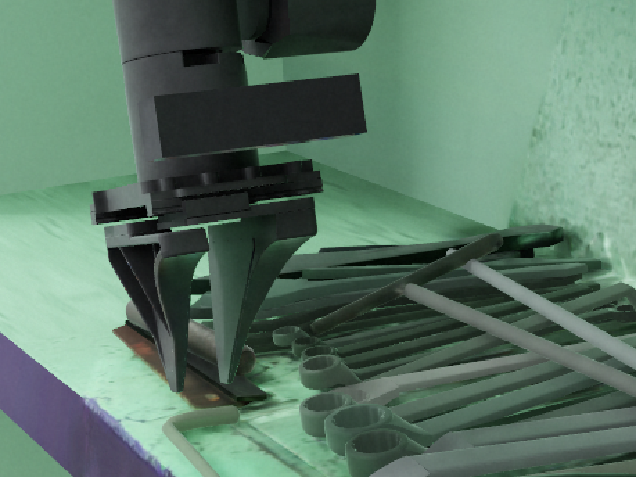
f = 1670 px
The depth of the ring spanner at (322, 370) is 0.884 meters.
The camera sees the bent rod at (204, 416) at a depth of 0.872 meters.
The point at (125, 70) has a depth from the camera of 0.765 meters.
